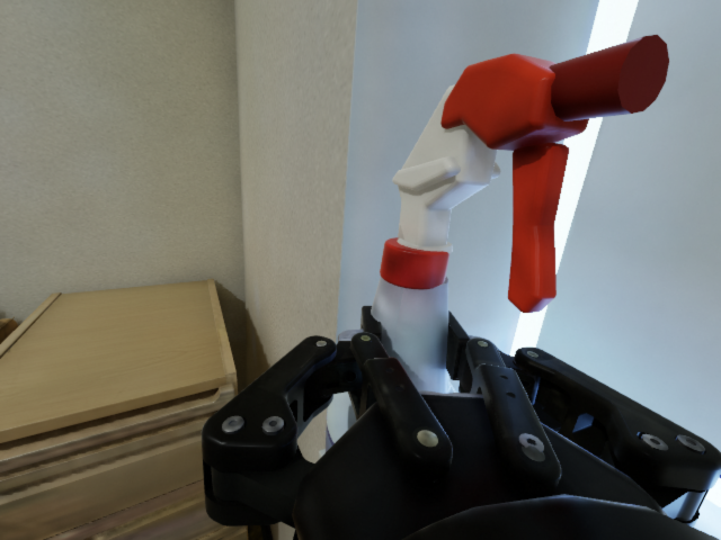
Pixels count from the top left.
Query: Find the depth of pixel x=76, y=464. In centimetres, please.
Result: 44.1
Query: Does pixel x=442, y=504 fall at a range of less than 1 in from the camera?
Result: no
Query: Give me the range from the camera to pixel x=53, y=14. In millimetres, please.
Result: 659
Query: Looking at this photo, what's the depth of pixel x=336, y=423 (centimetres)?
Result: 15.7
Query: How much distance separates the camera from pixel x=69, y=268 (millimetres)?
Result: 800
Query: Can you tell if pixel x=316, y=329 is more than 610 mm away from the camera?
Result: no
